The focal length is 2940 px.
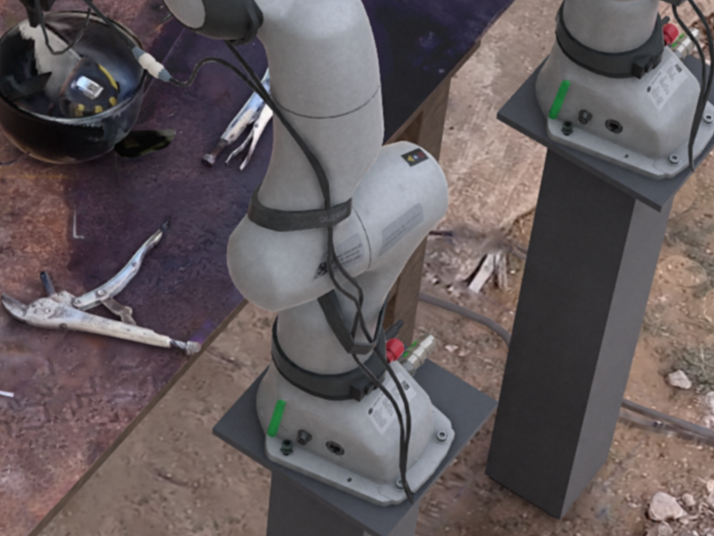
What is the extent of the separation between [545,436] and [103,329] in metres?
0.943

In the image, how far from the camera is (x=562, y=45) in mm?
3510

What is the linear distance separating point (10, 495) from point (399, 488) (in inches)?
16.92

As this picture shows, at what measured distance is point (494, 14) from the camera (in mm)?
3705

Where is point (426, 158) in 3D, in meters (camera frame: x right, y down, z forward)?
(0.072, -0.114, 3.058)

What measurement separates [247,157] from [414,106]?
0.746 feet

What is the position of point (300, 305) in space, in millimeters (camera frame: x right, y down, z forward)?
(-60, 40, 3123)

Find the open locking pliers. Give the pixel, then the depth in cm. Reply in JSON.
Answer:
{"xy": [60, 311], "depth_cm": 337.2}

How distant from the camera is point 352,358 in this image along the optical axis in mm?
3167

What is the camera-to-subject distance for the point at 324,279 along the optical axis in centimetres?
300.0

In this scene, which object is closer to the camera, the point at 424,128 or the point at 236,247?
the point at 236,247

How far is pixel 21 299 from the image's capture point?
339.7 cm

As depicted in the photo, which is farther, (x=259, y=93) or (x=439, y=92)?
(x=439, y=92)

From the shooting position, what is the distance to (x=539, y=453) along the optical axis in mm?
4149

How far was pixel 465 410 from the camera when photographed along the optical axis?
10.936 ft

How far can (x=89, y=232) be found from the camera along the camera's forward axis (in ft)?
11.354

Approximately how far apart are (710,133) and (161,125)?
66.7cm

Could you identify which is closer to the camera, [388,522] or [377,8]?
[388,522]
